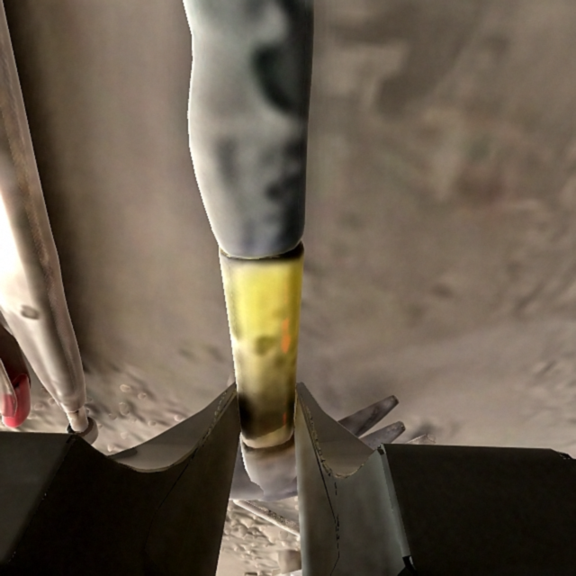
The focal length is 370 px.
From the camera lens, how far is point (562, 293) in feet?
0.416

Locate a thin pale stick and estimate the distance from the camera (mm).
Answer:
(260, 510), 249 mm

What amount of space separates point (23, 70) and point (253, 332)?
8.6 centimetres

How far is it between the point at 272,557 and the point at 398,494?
0.388 meters

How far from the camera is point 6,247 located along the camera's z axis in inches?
4.12

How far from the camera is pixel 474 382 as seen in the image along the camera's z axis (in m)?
0.161

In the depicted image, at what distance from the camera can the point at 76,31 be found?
0.085m

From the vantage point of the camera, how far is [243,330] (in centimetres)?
10.3

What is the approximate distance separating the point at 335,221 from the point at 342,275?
21 mm

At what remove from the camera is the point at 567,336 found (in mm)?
140

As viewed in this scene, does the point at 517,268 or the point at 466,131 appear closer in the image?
the point at 466,131

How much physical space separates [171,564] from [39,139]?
10.8cm

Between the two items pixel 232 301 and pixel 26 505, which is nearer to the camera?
pixel 26 505

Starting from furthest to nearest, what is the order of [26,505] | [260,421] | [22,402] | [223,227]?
[22,402] → [260,421] → [223,227] → [26,505]

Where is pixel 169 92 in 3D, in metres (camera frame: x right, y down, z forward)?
(-0.029, -0.049, 0.092)

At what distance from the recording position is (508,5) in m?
0.078

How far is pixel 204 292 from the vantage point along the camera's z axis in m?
0.134

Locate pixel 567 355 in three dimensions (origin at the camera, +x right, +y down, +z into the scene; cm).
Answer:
(11.0, 2.7, 14.7)
